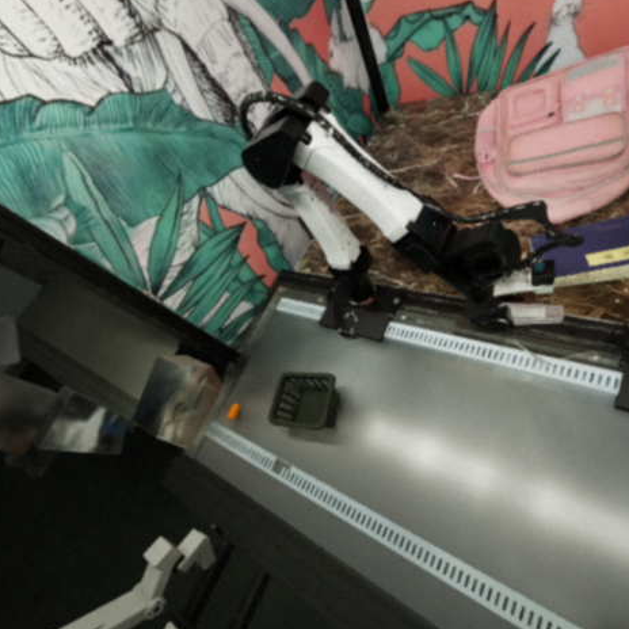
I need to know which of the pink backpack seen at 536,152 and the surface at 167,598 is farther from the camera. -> surface at 167,598
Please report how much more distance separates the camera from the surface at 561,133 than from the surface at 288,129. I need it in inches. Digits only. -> 11.3
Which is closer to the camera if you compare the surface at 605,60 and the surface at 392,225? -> surface at 392,225
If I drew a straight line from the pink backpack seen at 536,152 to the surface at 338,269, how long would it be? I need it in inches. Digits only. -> 21.2
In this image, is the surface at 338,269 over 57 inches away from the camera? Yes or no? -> no
